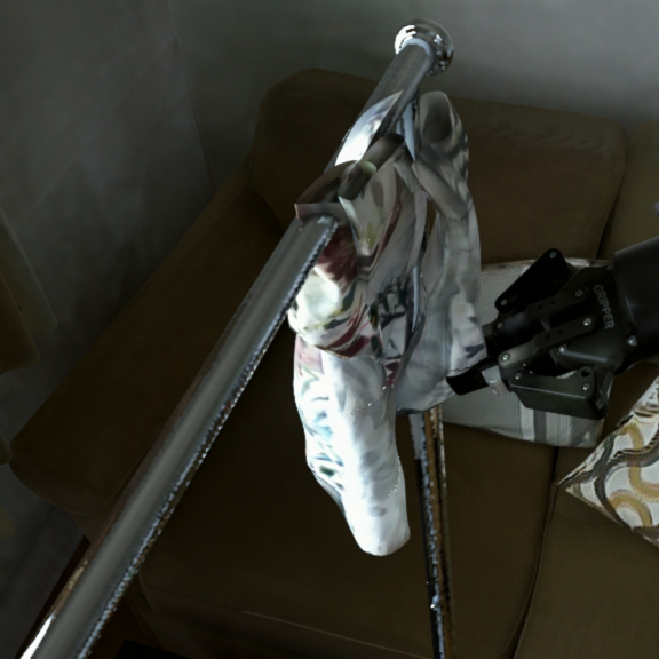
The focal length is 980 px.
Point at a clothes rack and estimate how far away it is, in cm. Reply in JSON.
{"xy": [274, 301], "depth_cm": 42.9}
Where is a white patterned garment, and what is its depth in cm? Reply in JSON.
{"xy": [374, 286], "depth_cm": 53.4}
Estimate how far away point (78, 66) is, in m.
1.91
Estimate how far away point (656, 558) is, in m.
1.65
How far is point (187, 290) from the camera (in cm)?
175.0
